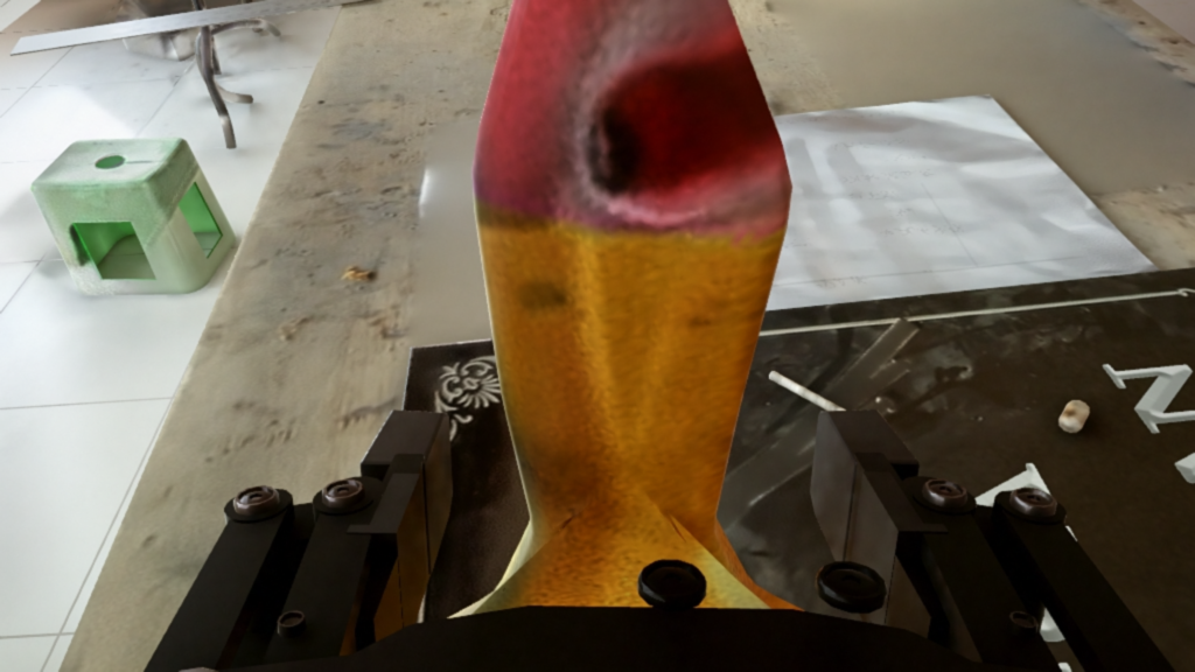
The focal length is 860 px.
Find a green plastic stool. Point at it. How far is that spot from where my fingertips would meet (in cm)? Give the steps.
Where the fingertips would meet: at (632, 457), depth ≈ 13.2 cm
Green plastic stool: at (99, 187), depth ≈ 154.2 cm
Forward = object depth - fingertip depth = 154.2 - 13.2 = 141.0 cm
Right of the fingertips ≈ -89.6 cm
Down from the fingertips ≈ -28.5 cm
Straight-line distance = √(forward² + right² + down²) = √(141.0² + (-89.6)² + (-28.5)²) = 169.5 cm
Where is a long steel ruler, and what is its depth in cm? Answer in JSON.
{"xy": [154, 23], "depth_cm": 73.7}
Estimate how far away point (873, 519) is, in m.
0.104
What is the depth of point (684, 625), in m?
0.076
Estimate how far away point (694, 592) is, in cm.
7.3
